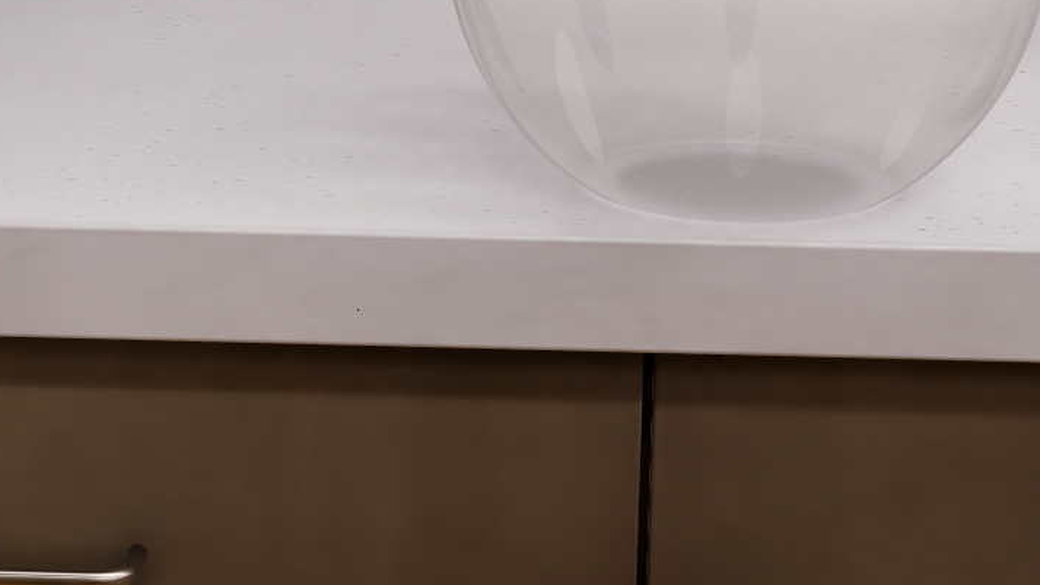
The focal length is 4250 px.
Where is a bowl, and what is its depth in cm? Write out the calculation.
Pixel: (654, 86)
Edge pixels: (465, 40), (1029, 40)
Apparent span = 1029 - 465 = 564 px
True span: about 17.7 cm
Distance = focal length * true span / apparent span = 4250 * 17.7 / 564 = 133.4 cm
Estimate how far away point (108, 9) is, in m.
1.627
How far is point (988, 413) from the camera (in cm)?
137.7
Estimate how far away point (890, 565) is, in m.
1.395
